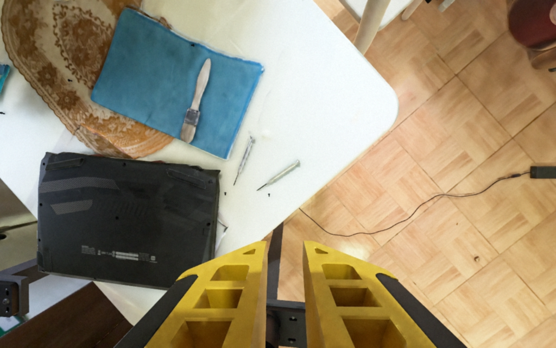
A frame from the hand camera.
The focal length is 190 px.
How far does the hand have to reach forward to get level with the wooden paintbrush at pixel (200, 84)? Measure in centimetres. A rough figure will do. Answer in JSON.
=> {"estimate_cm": 33}
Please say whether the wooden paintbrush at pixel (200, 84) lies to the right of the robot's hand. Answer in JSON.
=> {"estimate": false}
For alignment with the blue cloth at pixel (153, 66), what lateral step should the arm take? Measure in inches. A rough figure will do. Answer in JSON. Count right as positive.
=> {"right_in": -10}
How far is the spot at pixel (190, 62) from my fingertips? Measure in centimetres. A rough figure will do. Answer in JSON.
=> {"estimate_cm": 41}
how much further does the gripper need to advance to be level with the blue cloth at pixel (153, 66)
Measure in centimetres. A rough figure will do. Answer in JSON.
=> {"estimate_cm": 35}
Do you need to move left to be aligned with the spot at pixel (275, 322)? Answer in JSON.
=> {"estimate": true}
